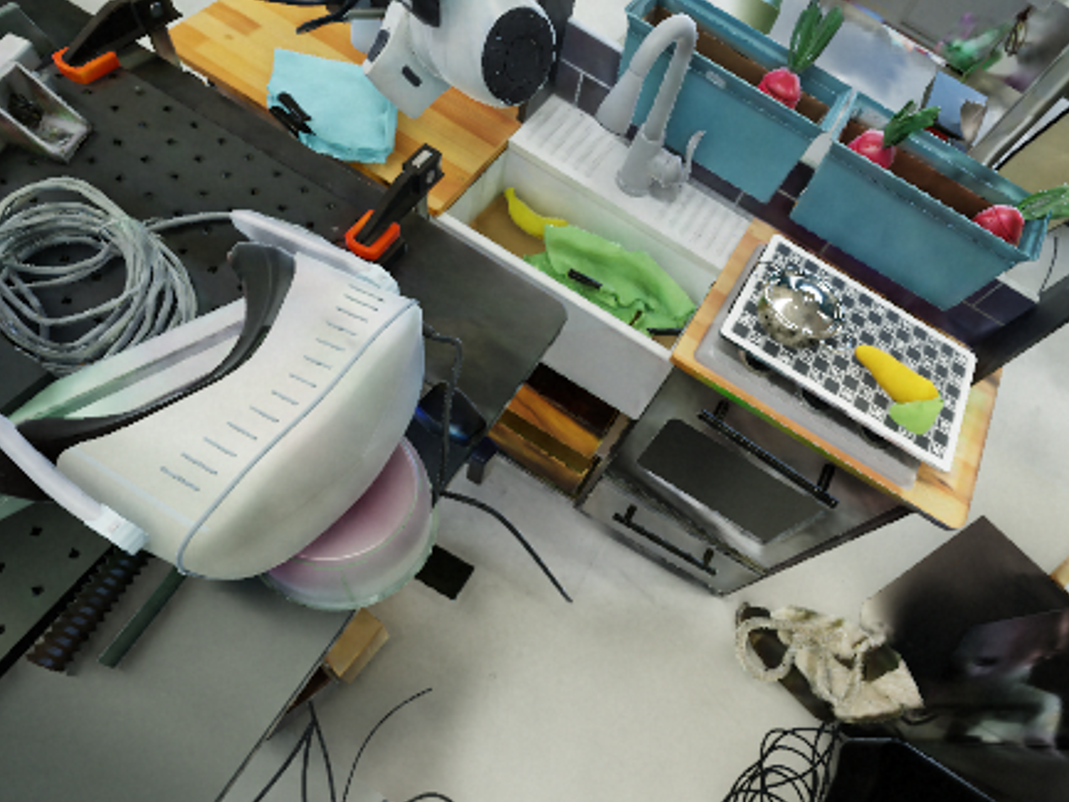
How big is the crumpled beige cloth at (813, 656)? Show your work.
Physical size ≈ 37.8 cm
Edges: (738, 608), (903, 715)
Apparent size = √((903 - 738)² + (715 - 608)²) = 197 px
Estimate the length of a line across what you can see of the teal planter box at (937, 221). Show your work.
Physical size ≈ 24.4 cm
Edges: (824, 154), (1011, 266)
Apparent size = √((1011 - 824)² + (266 - 154)²) = 218 px
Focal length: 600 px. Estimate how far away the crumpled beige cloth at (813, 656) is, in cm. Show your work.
Depth = focal length × physical size / apparent size = 600 × 37.8 / 197 = 115.1 cm
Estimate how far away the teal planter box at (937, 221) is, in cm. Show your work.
Depth = focal length × physical size / apparent size = 600 × 24.4 / 218 = 67.2 cm
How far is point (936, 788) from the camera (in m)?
1.004
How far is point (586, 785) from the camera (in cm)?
104.3
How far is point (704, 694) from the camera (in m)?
1.146
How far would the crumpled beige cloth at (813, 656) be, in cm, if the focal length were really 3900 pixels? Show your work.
Depth = focal length × physical size / apparent size = 3900 × 37.8 / 197 = 748.3 cm
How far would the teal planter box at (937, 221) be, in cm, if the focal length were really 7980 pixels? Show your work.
Depth = focal length × physical size / apparent size = 7980 × 24.4 / 218 = 893.2 cm
